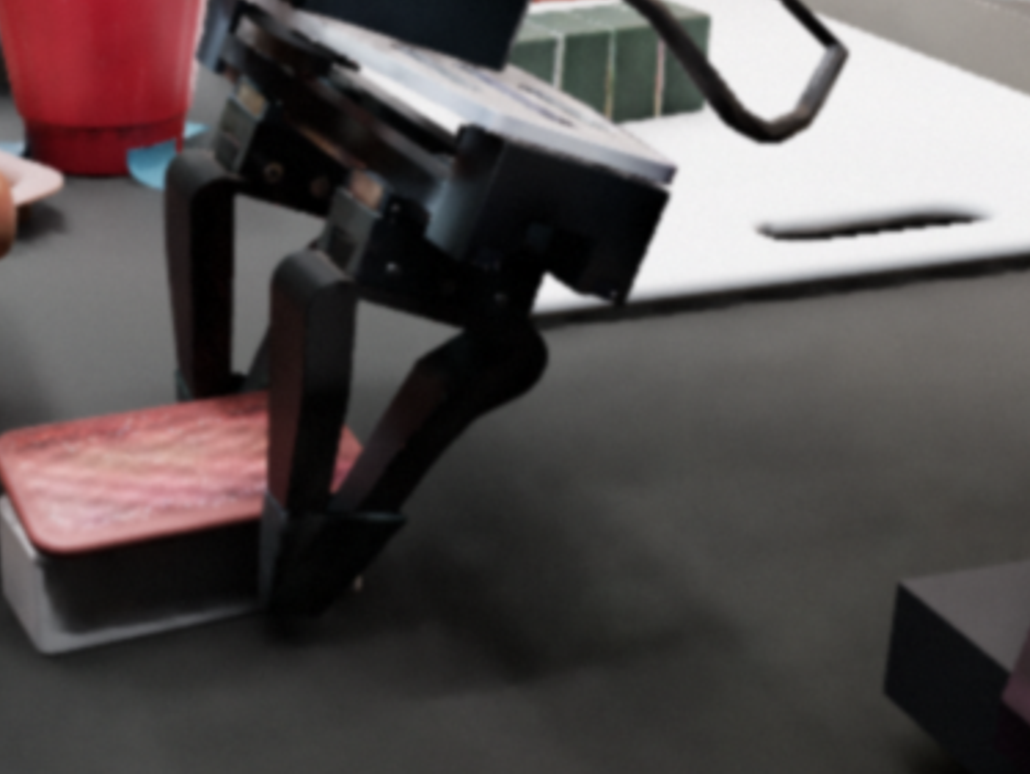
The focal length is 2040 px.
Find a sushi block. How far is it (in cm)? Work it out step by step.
Position in the image: (640, 97)
Opposite edges: (605, 5), (650, 118)
Size in the image = √((650 − 605)² + (118 − 5)²) = 122 px
Actual size ≈ 4.6 cm
Depth = focal length × actual size ÷ size in the image = 2040 × 4.6 ÷ 122 = 76.9 cm
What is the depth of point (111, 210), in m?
0.69
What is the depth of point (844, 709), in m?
0.40
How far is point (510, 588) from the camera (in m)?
0.44
